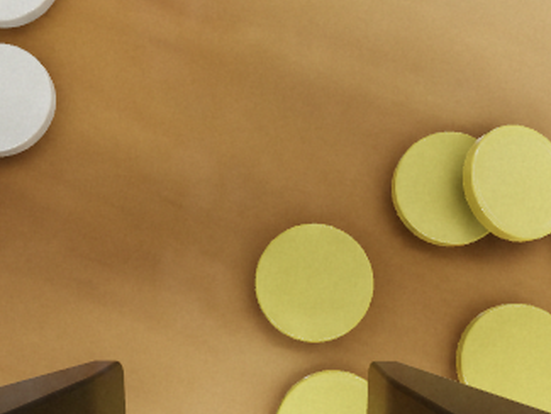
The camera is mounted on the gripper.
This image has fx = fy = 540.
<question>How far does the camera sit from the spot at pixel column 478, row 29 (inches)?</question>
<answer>~5.8 in.</answer>
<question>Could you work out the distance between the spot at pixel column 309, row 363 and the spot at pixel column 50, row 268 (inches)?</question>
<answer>~2.6 in.</answer>
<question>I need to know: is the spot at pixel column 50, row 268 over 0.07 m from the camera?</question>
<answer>Yes.</answer>
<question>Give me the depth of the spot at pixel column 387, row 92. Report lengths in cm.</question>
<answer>~14.4 cm.</answer>
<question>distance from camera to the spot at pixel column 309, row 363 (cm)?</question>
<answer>~12.8 cm.</answer>
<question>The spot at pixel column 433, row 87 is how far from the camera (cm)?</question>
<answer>~14.5 cm.</answer>
